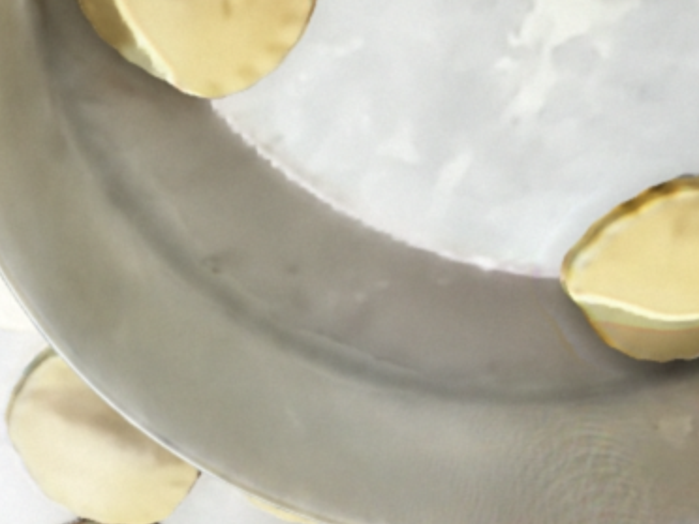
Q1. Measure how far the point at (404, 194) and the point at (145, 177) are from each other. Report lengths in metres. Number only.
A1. 0.062

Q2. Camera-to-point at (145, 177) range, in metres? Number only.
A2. 0.352

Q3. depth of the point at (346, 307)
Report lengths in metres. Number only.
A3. 0.369

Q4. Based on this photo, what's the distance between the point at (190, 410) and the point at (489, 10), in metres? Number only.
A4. 0.112

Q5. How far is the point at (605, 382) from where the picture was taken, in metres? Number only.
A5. 0.379

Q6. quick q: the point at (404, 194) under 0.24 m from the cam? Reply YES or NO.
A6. NO

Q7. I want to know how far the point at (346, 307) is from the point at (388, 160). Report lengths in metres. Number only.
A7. 0.041

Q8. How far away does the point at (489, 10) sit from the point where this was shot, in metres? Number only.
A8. 0.334

